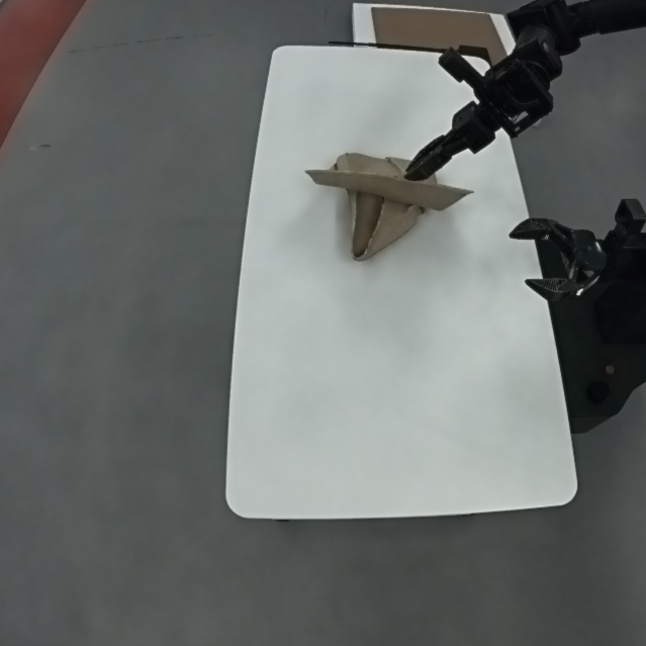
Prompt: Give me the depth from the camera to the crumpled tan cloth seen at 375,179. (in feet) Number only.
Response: 3.1

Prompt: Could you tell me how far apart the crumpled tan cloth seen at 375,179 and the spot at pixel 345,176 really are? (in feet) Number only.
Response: 0.2

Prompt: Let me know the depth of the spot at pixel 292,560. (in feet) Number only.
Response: 4.9

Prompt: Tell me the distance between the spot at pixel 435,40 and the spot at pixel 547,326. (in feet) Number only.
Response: 6.8

